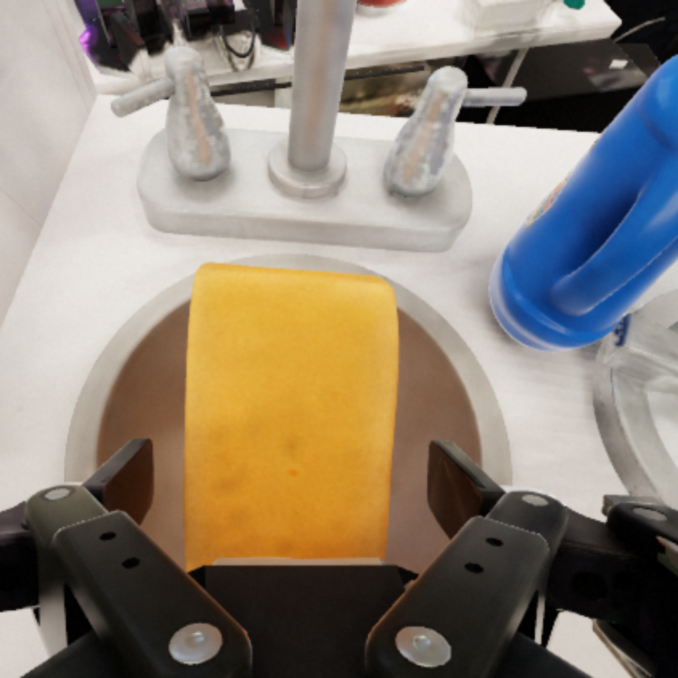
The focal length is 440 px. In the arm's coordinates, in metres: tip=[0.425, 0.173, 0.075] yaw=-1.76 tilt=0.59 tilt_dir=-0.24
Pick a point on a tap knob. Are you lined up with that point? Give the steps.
Tap knob: pixel (195, 143)
Going straight down, the gripper lands at: (282, 491)
Gap right in the picture ≈ -0.040 m
Gap up in the picture ≈ 0.124 m
Picture right, in the arm's axes = (cos(yaw), sin(yaw)) = (cos(-1.76), sin(-1.76)) = (-0.188, -0.982)
Picture up, in the arm's axes = (-sin(yaw), cos(yaw)) = (0.982, -0.188)
Move = gap right * picture right + gap up * picture up = -0.040 * (-0.188, -0.982) + 0.124 * (0.982, -0.188) = (0.129, 0.016) m
Target = tip + move = (0.425, 0.173) + (0.129, 0.016) = (0.554, 0.189) m
Length of the move = sqrt(0.129^2 + 0.016^2) = 0.130 m
Lined up (within 0.02 m)? 0.130 >= 0.02, so no
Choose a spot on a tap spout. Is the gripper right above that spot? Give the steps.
Tap spout: pixel (318, 102)
Going straight down, the gripper lands at: (282, 491)
Gap right in the picture ≈ 0.009 m
Gap up in the picture ≈ 0.124 m
Picture right, in the arm's axes = (cos(yaw), sin(yaw)) = (cos(-1.76), sin(-1.76)) = (-0.188, -0.982)
Picture up, in the arm's axes = (-sin(yaw), cos(yaw)) = (0.982, -0.188)
Move = gap right * picture right + gap up * picture up = 0.009 * (-0.188, -0.982) + 0.124 * (0.982, -0.188) = (0.120, -0.032) m
Target = tip + move = (0.425, 0.173) + (0.120, -0.032) = (0.545, 0.141) m
Length of the move = sqrt(0.120^2 + (-0.032)^2) = 0.124 m
Lined up (within 0.02 m)? 0.124 >= 0.02, so no
